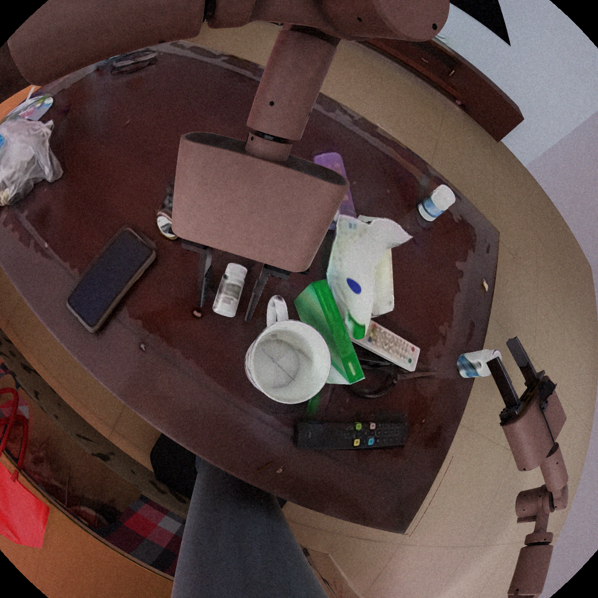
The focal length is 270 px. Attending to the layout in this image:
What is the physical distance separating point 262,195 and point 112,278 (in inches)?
10.01

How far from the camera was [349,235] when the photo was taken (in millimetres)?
373

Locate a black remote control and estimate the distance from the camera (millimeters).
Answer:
[387,440], 342 millimeters

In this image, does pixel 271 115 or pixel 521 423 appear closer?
pixel 271 115

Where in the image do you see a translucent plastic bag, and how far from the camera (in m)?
(38, 160), 0.265 m

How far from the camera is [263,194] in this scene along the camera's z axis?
20.3cm

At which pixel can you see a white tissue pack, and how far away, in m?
(354, 274), 0.348 m

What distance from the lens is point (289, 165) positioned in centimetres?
19.5

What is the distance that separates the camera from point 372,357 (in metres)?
0.373

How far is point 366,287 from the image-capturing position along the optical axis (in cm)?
35.0

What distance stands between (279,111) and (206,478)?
0.569 metres

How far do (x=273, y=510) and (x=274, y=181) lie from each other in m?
0.435

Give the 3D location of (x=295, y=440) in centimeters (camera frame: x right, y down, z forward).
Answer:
(-0.4, 18.4, 31.7)

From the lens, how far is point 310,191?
19.9 centimetres

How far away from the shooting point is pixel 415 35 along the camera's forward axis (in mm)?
82

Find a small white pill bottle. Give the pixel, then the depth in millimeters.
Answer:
[225,288], 323 millimeters

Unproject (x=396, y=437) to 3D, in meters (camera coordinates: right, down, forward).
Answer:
(0.146, 0.207, 0.346)

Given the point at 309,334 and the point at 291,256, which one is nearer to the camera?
the point at 291,256

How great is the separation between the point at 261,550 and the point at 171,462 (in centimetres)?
59.6

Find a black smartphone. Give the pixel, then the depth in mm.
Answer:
(100, 284), 299 mm

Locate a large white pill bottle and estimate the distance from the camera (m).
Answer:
[471,367], 0.393 m

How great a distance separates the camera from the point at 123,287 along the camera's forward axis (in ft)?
1.012

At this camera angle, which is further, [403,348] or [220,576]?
[403,348]
